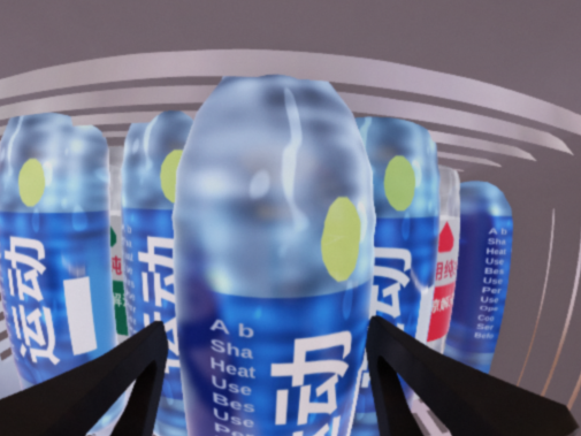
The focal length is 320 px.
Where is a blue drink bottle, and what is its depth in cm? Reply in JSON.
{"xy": [257, 296], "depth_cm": 7.6}
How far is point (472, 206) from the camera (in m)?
0.171
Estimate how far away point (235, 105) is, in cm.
8.4
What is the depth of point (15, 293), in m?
0.121
